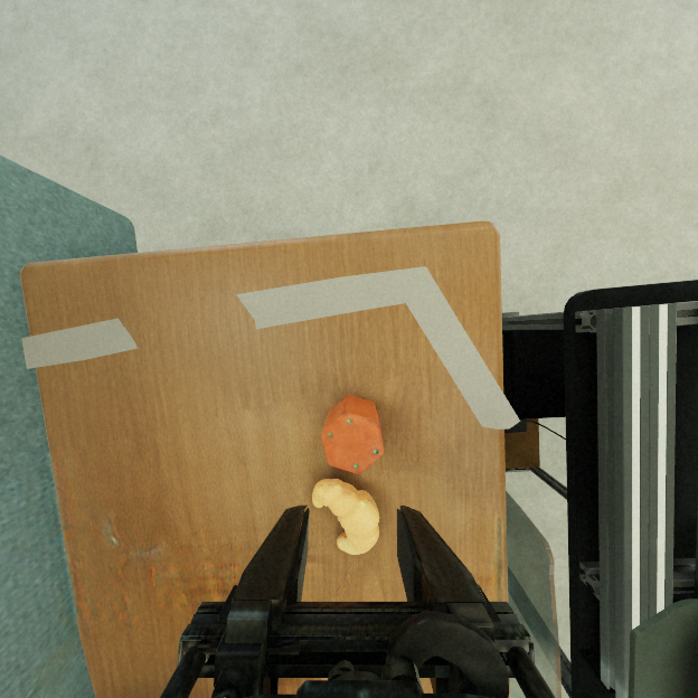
I need the depth offset of the surface at [184, 506] relative to the hexagonal block @ [361, 427], please.
The additional distance from the camera to the surface at [184, 506], beyond the hexagonal block @ [361, 427], is 53 mm.
I need the depth offset of the toy croissant @ [366, 513] relative to the surface at [409, 569], please.
The additional distance from the camera to the toy croissant @ [366, 513], beyond the surface at [409, 569], is 80 mm.
I need the depth offset of the surface at [618, 237] relative to the surface at [548, 403], please.
The additional distance from the camera to the surface at [618, 237], beyond the surface at [548, 403], is 408 mm.
I need the depth offset of the surface at [431, 153] relative to the surface at [13, 543], please.
The additional distance from the camera to the surface at [431, 153], beyond the surface at [13, 543], is 608 mm.
